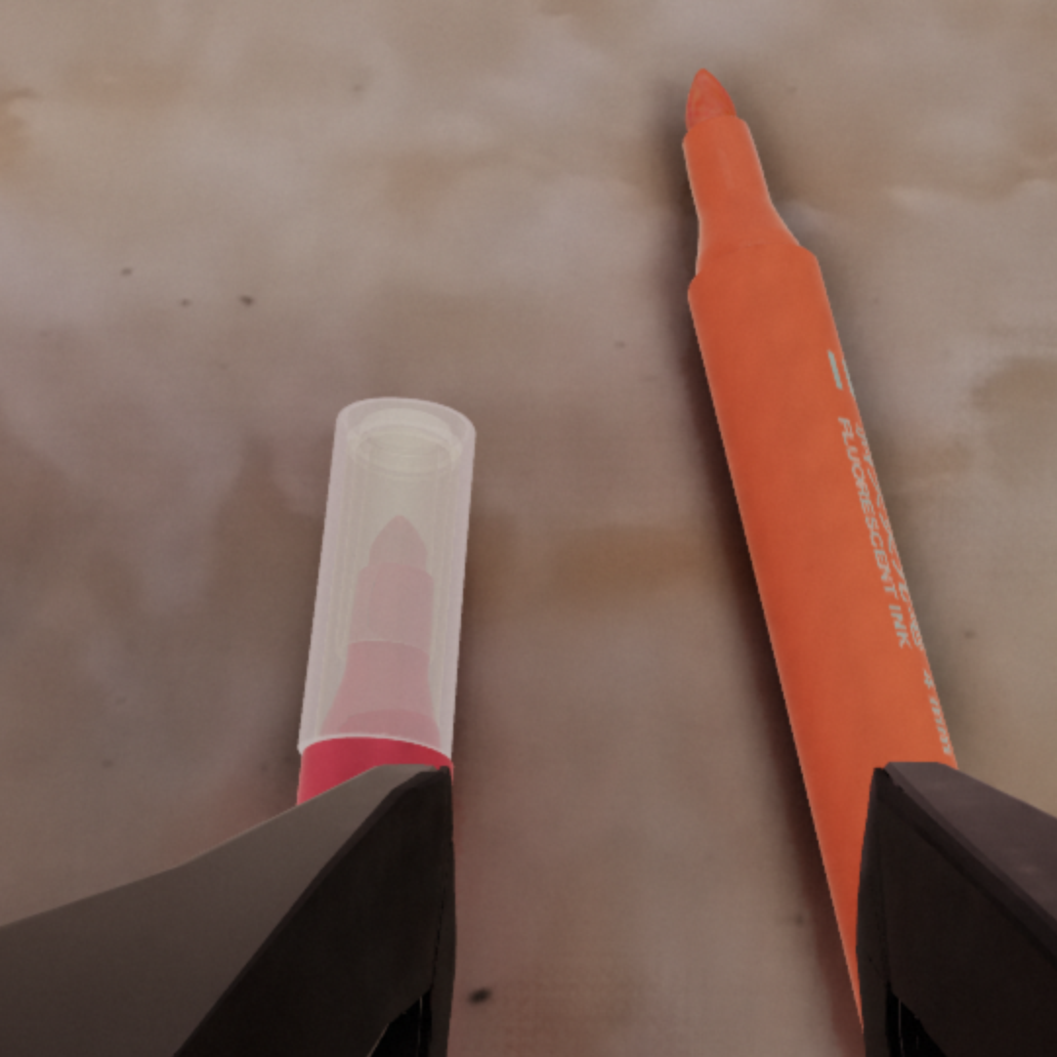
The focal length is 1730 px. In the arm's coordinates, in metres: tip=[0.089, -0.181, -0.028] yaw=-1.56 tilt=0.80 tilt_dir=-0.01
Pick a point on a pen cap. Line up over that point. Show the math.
Pen cap: pixel (399, 567)
Going straight down, the gripper lands at: (631, 1037)
Error right in the picture ≈ -0.024 m
Error up in the picture ≈ 0.043 m
Picture right, in the arm's axes = (cos(yaw), sin(yaw)) = (cos(-1.56), sin(-1.56)) = (0.011, -1.000)
Picture up, in the arm's axes = (-sin(yaw), cos(yaw)) = (1.000, 0.011)
Move = error right * picture right + error up * picture up = -0.024 * (0.011, -1.000) + 0.043 * (1.000, 0.011) = (0.043, 0.024) m
New position = tip + move = (0.089, -0.181) + (0.043, 0.024) = (0.132, -0.157) m
Length of the move = sqrt(0.043^2 + 0.024^2) = 0.049 m
Already lined up (within 0.02 m)? 0.049 >= 0.02, so no
